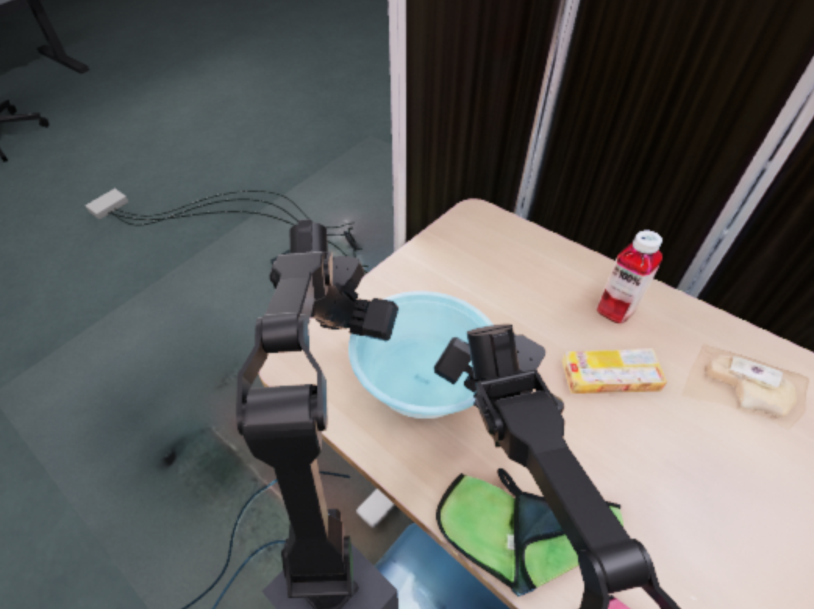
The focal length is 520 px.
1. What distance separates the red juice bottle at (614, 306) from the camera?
About 96.9 centimeters
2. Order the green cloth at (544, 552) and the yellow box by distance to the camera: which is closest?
The green cloth
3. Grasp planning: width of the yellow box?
About 7.7 centimeters
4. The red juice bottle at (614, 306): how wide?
About 6.6 centimeters
